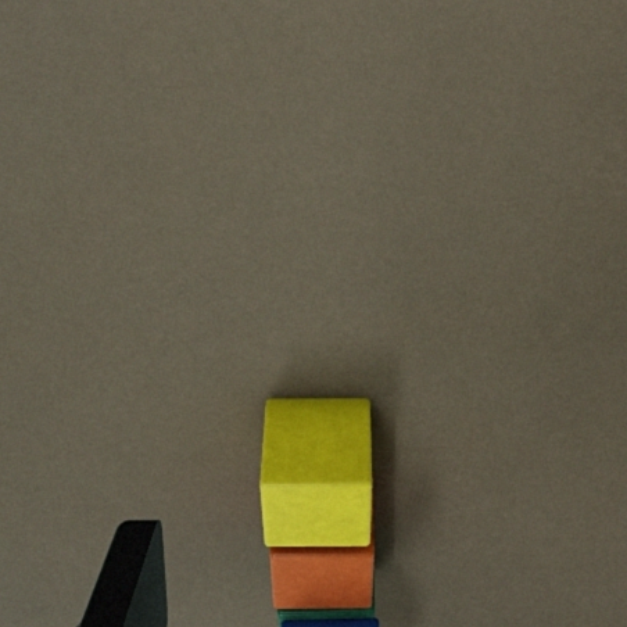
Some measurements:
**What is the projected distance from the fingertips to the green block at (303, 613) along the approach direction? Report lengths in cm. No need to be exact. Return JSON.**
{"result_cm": 30}

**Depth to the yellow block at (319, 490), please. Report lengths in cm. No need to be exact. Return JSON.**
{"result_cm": 47}

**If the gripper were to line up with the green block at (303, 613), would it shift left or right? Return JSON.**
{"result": "left"}

